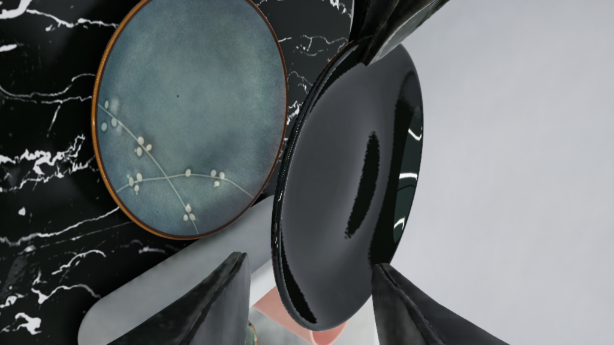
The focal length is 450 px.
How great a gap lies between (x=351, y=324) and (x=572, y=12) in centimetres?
41.8

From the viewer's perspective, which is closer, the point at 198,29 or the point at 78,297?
the point at 78,297

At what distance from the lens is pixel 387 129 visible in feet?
0.896

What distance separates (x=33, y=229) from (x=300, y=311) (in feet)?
0.676

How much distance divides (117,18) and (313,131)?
0.660 feet

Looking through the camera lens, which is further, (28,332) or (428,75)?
(428,75)

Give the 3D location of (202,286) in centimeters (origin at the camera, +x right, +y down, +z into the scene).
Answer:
(-2.6, 2.9, 11.3)

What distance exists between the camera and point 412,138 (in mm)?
284

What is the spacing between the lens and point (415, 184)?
0.294m

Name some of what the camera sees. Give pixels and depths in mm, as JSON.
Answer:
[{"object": "black saucer", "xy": [343, 147], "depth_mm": 230}, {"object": "grey blue plate", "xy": [178, 59], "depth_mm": 364}]

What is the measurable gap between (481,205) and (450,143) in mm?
85

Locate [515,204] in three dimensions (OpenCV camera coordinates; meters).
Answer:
(0.244, 0.037, 0.525)

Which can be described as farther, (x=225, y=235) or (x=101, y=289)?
(x=225, y=235)

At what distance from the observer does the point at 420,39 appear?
1.806 feet

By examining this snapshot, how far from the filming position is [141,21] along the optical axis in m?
0.313

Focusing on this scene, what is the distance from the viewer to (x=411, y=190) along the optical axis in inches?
11.58

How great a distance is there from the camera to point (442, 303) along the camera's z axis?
603 mm

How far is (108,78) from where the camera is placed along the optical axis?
0.983 feet
